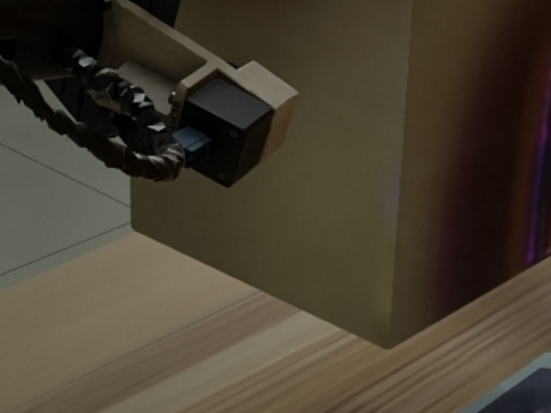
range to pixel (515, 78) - 70.2 cm
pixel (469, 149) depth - 69.0 cm
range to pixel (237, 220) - 73.9 cm
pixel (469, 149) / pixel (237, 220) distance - 13.1 cm
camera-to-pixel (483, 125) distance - 69.2 cm
